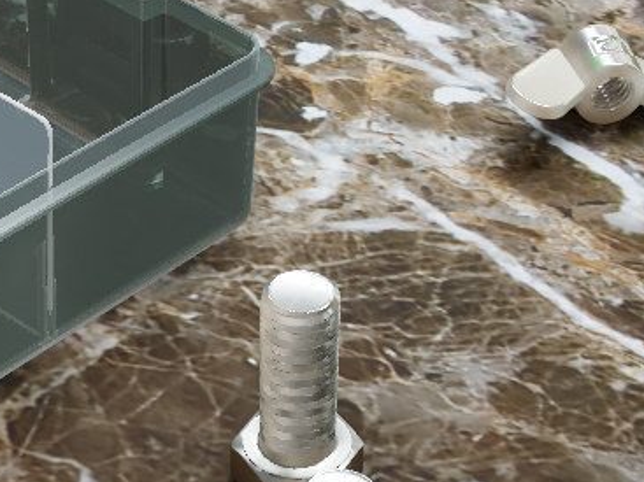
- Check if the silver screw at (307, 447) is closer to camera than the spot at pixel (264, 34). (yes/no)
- Yes.
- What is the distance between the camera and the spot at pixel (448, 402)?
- It's 604 millimeters away.
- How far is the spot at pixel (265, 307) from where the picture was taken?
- Around 554 millimeters.
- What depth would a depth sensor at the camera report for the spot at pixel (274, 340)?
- 555 millimeters, roughly.
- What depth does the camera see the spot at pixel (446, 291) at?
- That's 633 millimeters.
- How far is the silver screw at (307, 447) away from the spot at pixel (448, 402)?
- I get 46 millimeters.
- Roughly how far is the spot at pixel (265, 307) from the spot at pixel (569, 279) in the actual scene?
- The distance is about 107 millimeters.
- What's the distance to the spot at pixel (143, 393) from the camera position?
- The depth is 604 millimeters.
